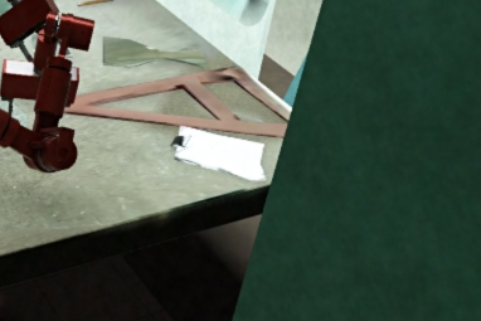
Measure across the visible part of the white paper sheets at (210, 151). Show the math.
True span ~ 23.2 cm
Edges: (171, 143), (259, 163)
Apparent span = sqrt((259 - 171)**2 + (163 - 143)**2) = 90 px
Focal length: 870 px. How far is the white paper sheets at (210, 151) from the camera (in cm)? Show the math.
Depth = focal length * true span / apparent span = 870 * 23.2 / 90 = 224.3 cm
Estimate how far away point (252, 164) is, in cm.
223.0
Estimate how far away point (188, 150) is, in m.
2.242
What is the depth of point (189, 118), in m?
2.373
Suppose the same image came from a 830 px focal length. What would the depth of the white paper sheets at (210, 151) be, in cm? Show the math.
Depth = focal length * true span / apparent span = 830 * 23.2 / 90 = 214.0 cm
